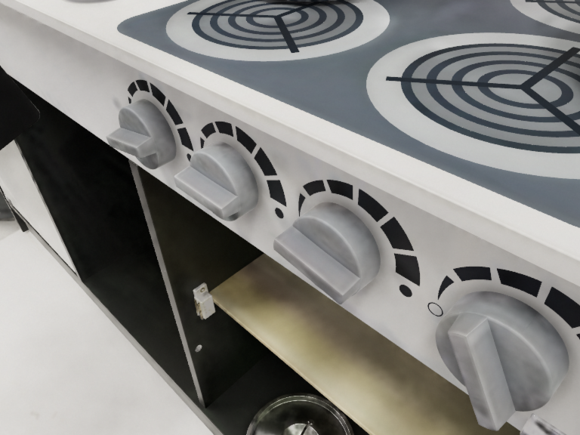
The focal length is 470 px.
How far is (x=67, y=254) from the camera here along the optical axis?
686 mm

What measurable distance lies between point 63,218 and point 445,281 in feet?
1.93

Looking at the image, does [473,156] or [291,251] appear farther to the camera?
[291,251]

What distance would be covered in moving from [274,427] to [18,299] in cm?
52.2

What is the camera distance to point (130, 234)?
732mm

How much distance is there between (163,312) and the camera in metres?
0.66

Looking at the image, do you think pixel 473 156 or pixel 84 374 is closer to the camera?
pixel 473 156

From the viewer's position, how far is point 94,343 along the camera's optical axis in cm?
71.8

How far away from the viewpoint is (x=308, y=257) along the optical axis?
0.627ft

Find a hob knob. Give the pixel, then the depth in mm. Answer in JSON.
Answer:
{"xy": [497, 356], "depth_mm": 152}

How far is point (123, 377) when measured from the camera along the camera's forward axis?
67.3cm

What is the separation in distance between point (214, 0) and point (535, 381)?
25.4 cm

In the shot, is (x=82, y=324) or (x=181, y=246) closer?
(x=181, y=246)

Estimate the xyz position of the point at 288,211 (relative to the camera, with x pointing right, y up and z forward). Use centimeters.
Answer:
(-0.1, 0.3, 22.1)

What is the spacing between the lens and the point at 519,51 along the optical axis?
0.21m

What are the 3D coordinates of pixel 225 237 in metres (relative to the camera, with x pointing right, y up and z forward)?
(-0.060, -0.019, 0.437)

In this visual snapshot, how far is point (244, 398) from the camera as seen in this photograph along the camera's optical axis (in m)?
0.56
